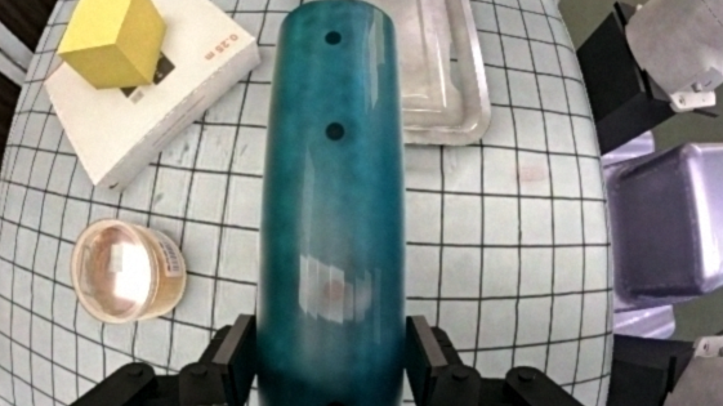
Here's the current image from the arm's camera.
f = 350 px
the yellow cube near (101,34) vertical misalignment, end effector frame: up 16 centimetres
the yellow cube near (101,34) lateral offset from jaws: left 19 centimetres
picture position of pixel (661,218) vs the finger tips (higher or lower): higher
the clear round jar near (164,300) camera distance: 23 centimetres
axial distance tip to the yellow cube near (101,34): 11 centimetres
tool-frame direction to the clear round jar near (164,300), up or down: down
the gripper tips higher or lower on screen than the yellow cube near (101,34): lower
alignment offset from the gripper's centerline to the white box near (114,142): left 20 centimetres; up 8 centimetres
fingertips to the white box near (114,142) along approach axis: 15 centimetres
